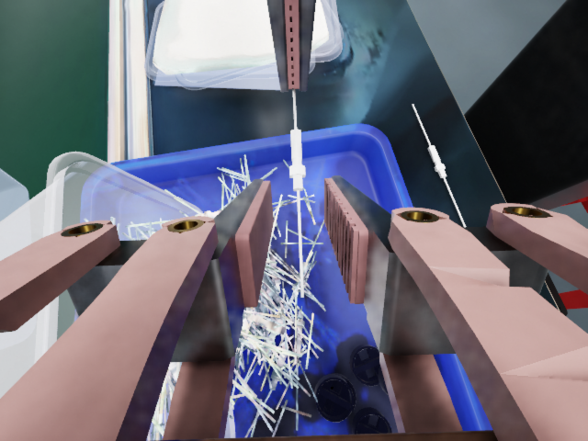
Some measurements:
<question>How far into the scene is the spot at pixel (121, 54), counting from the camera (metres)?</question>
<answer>0.295m</answer>
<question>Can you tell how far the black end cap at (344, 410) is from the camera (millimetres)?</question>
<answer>172mm</answer>
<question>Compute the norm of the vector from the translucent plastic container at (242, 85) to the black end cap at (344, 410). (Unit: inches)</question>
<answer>12.1in</answer>
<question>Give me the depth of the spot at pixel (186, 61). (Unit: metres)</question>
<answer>0.258m</answer>
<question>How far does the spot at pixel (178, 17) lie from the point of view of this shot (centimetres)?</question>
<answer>27.6cm</answer>
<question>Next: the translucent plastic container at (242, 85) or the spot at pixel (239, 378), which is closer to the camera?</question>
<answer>the spot at pixel (239, 378)</answer>
